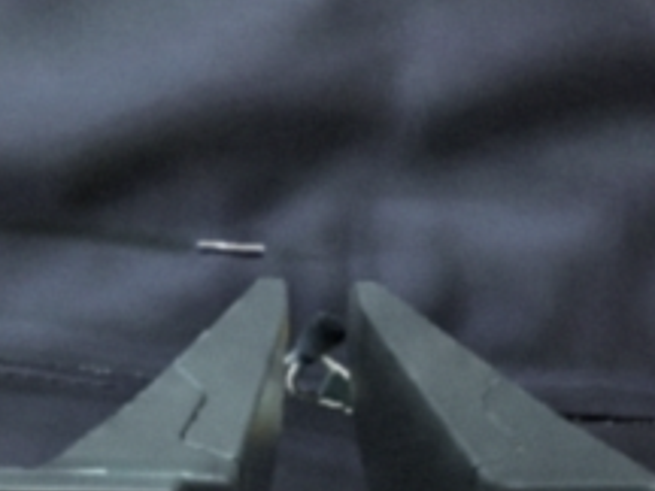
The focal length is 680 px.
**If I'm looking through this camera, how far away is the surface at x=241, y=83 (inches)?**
The depth is 5.1 in.

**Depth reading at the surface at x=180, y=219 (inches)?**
The surface at x=180, y=219 sits about 5.3 in away.

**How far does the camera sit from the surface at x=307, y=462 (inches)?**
About 5.0 in.

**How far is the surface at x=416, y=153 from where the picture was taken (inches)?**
About 5.6 in.

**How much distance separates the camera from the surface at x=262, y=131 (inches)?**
5.2 in or so.

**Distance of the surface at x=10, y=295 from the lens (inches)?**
It's about 5.0 in away.

